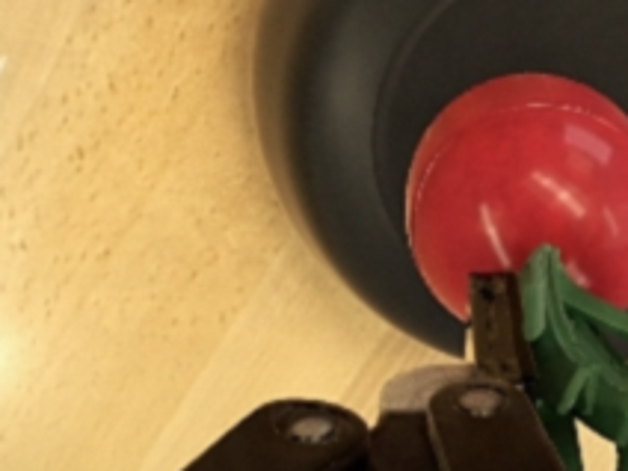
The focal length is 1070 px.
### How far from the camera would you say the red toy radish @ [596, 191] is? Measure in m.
0.183 metres.

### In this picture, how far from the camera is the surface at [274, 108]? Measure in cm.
27.7 centimetres.

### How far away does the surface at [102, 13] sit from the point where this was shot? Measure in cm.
31.6 centimetres.

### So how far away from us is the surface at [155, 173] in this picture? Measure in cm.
33.2 centimetres.

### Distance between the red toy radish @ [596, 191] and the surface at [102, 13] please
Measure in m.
0.182 metres.

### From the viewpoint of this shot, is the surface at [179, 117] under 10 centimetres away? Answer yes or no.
No.

